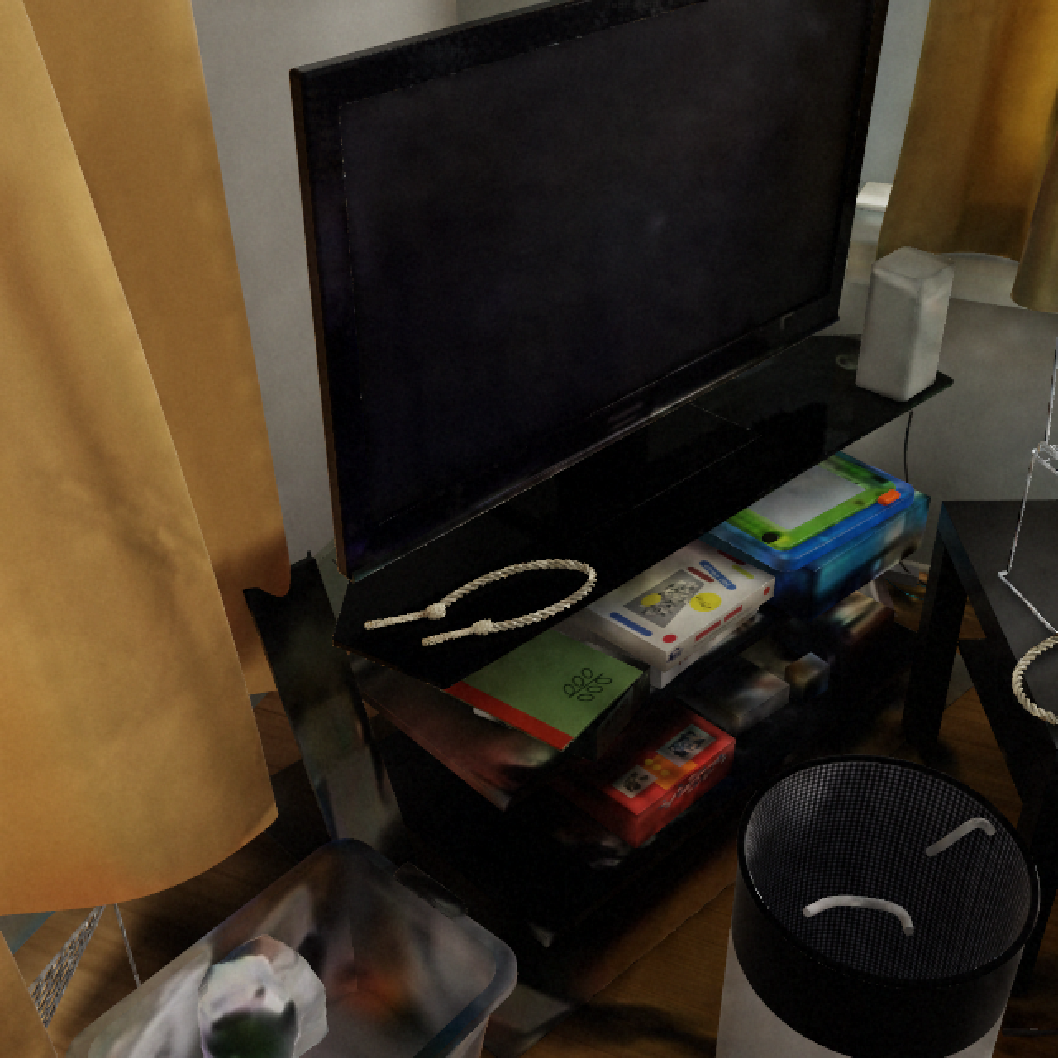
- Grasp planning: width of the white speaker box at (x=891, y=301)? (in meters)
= 0.13
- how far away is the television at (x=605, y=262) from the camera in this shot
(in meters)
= 1.72
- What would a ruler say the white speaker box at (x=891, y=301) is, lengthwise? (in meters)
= 0.24
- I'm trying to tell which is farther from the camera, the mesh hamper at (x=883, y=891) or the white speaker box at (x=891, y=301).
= white speaker box
